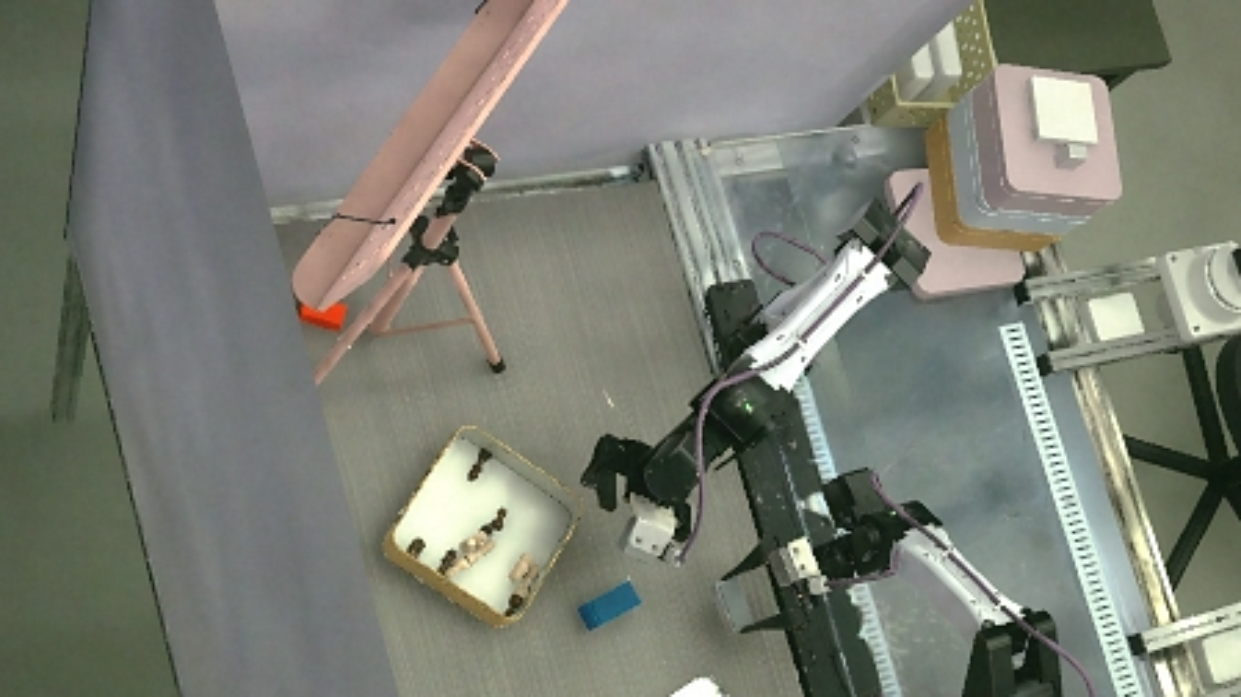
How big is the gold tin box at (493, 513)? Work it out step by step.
Real size ≈ 19.3 cm
Opposite edges: (441, 594), (527, 462)
Size in the image = √((527 − 441)² + (594 − 462)²) = 158 px
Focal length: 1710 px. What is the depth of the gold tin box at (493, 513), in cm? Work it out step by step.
Distance from the camera = focal length × real size / size in the image = 1710 × 19.3 / 158 = 208.9 cm
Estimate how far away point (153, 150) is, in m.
1.42
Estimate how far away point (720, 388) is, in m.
1.82
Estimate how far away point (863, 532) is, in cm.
196.7
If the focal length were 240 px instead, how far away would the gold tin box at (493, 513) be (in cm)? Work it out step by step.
Distance from the camera = focal length × real size / size in the image = 240 × 19.3 / 158 = 29.3 cm
